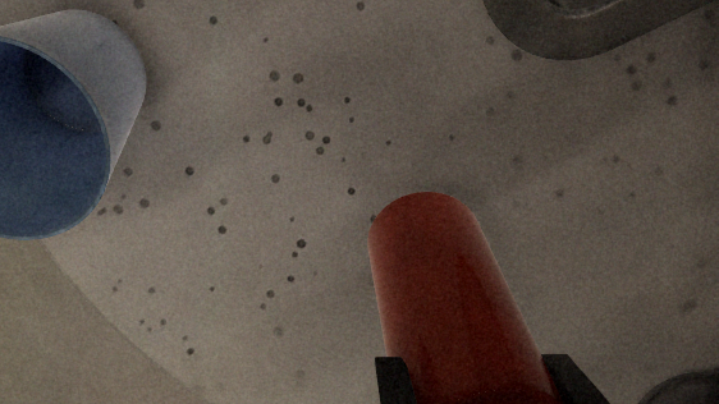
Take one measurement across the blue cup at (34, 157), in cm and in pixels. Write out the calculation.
Real size ≈ 4.9 cm
Edge pixels: (1, 25), (54, 235)
Size in pixels = √((54 - 1)² + (235 - 25)²) = 217 px
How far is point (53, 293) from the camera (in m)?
0.92
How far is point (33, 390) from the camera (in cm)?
99.8
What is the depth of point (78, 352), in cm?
96.4
